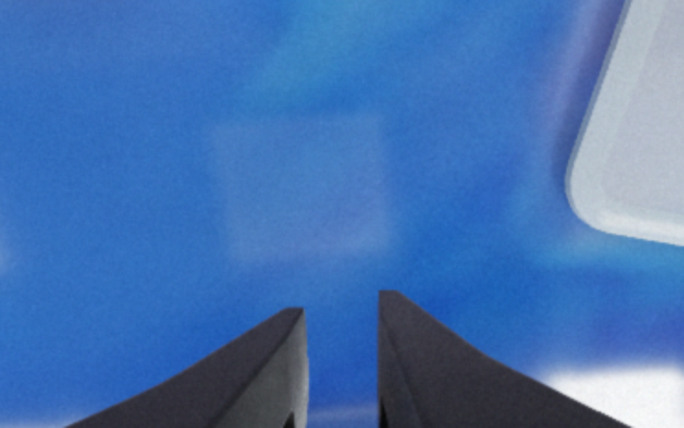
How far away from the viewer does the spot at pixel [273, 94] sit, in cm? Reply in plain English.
Depth: 12.3 centimeters.
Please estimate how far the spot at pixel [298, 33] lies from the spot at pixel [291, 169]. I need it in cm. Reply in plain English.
roughly 3.0 centimeters
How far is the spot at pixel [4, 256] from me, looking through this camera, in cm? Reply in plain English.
It's roughly 13.1 centimeters from the lens.
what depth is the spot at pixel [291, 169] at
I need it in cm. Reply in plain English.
About 12.9 centimeters from the camera.
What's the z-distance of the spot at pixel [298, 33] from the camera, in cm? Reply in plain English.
It's 12.0 centimeters away.
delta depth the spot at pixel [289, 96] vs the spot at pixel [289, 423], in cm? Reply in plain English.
About 5.7 centimeters.
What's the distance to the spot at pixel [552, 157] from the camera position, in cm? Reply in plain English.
Roughly 13.1 centimeters from the viewpoint.
